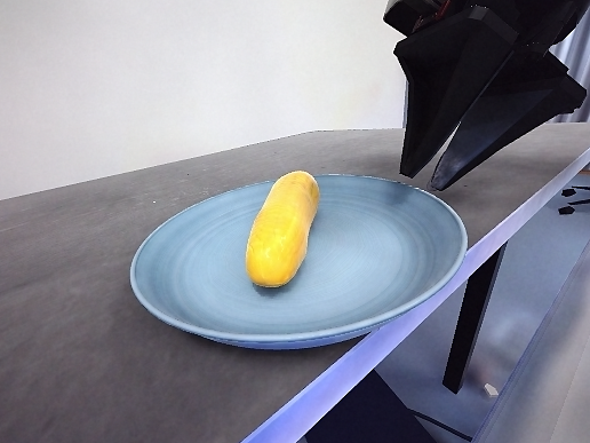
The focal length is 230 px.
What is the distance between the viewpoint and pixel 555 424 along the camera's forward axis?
0.229 feet

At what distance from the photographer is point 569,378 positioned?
0.262 feet

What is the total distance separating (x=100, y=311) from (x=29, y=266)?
0.456 feet

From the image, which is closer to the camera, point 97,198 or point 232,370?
point 232,370

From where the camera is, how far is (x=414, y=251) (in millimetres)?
144

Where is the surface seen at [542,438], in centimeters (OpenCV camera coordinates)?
(6.6, 5.9, 6.7)

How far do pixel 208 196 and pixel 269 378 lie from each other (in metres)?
0.28

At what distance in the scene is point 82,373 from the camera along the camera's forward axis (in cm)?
9.7

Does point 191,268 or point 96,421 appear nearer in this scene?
point 96,421

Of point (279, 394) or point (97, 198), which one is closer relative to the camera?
point (279, 394)

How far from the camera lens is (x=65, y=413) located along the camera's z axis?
8.3 centimetres

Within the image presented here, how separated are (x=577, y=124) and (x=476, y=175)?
35.5 centimetres

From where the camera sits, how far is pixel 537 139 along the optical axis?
1.237 ft

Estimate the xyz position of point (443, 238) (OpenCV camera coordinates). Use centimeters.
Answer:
(8.0, 1.0, 13.2)

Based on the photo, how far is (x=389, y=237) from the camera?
16.4cm

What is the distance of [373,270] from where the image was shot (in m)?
0.13

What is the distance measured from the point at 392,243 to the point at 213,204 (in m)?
0.16
